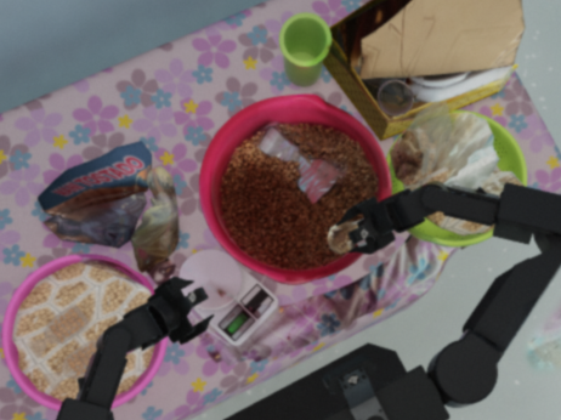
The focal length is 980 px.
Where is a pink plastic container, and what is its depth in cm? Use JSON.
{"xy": [26, 384], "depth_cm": 209.3}
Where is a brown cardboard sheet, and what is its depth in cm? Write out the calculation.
Position in the image: (420, 34)
Edges: (363, 37), (524, 20)
Size in the image = √((524 − 363)² + (37 − 20)²) = 162 px
Actual size ≈ 38.4 cm
Depth = focal length × actual size / size in the image = 980 × 38.4 / 162 = 232.3 cm
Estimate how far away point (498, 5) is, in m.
2.253
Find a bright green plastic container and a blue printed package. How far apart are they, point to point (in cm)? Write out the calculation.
Bright green plastic container: at (313, 43), depth ≈ 235.9 cm
Blue printed package: at (75, 188), depth ≈ 225.3 cm
Difference across the image ≈ 64.7 cm
Depth difference = 235.9 − 225.3 = 10.6 cm
Straight-line distance = √(difference across the image² + depth difference²) = √(64.7² + 10.6²) = 65.6 cm
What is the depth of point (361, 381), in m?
1.750
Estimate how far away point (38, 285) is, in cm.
214.8
